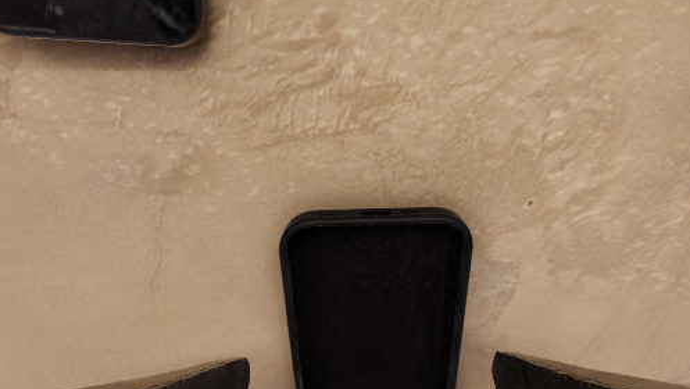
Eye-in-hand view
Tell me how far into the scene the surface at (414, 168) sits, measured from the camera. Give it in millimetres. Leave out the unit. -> 134
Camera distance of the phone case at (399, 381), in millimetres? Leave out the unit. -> 168
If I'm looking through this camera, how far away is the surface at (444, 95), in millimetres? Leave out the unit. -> 125
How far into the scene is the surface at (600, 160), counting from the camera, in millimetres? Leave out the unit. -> 130
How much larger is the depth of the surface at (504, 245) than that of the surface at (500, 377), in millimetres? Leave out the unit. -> 30
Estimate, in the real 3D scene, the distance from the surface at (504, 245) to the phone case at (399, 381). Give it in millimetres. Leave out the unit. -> 86
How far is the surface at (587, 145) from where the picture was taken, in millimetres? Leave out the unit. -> 129
